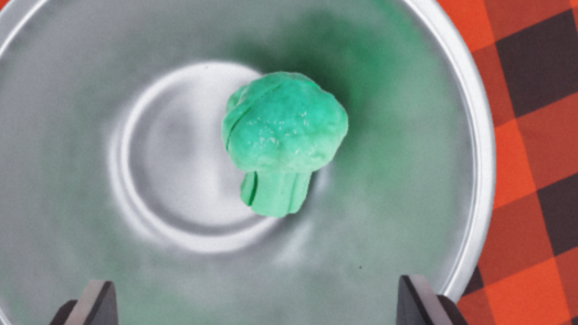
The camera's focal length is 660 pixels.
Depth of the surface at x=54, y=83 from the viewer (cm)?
25.1

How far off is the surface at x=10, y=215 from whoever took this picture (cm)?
24.3

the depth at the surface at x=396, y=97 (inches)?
10.7

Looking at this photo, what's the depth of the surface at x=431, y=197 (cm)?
27.0

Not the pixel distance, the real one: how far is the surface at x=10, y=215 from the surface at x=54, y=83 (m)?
0.053

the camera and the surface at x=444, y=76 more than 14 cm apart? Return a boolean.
True

